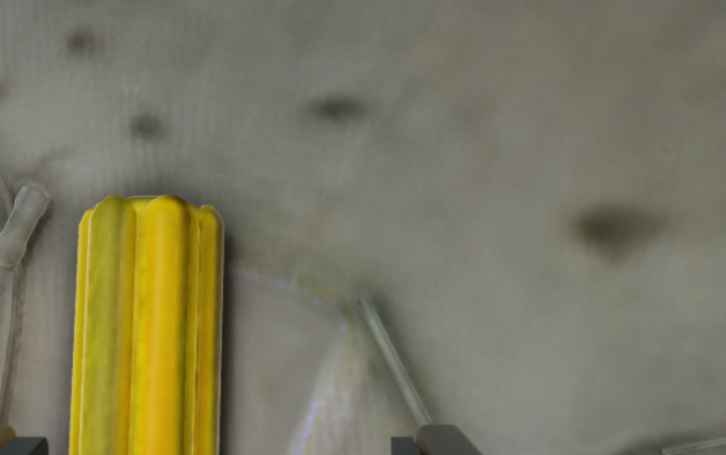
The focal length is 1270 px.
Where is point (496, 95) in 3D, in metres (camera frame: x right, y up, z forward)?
(0.018, 0.018, 0.172)

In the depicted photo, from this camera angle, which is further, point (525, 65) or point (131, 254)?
point (525, 65)

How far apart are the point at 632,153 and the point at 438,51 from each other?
2.9cm

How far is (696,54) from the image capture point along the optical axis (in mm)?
172

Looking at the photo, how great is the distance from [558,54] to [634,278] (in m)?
0.032

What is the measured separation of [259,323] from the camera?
16.7 centimetres

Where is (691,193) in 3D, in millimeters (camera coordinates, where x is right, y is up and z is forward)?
(43, 4, 168)

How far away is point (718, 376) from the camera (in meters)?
0.163

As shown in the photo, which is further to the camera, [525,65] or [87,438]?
[525,65]

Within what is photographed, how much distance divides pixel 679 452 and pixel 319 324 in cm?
4.8

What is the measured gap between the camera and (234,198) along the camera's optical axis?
0.560 ft

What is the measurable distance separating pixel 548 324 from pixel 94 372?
58mm

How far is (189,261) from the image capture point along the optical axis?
153 mm

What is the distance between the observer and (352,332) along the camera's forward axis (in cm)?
16.6

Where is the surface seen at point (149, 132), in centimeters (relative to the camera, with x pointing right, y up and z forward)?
(-2.9, 1.3, 17.3)

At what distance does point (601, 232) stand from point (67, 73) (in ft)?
0.248

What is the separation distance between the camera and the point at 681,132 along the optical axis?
170 mm

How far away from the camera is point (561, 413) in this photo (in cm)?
16.3

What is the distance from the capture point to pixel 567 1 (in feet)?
0.572

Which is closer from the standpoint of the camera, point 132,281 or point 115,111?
point 132,281
